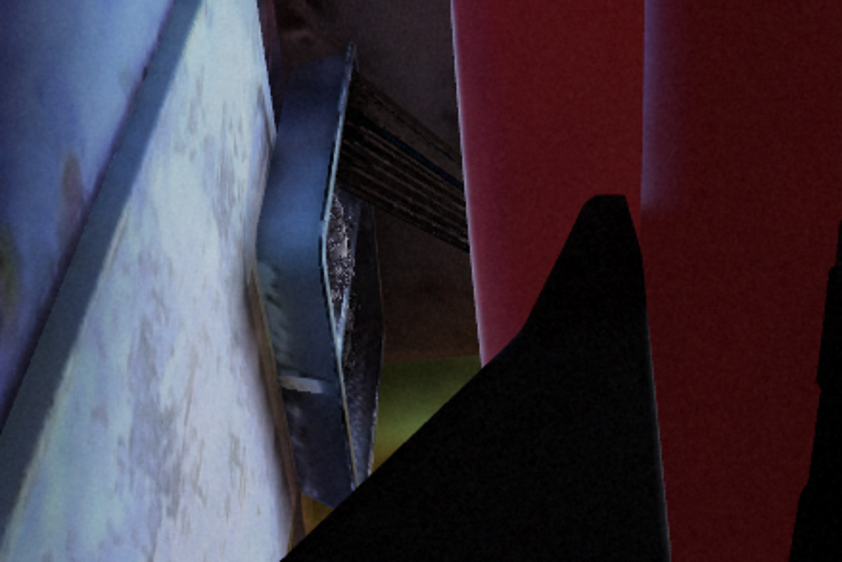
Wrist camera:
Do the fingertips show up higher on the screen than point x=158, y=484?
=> Yes.
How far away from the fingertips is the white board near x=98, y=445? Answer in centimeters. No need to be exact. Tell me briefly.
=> Estimated at 29 cm.
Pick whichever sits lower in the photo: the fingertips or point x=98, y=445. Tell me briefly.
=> In the photo, point x=98, y=445 appears lower than the fingertips.
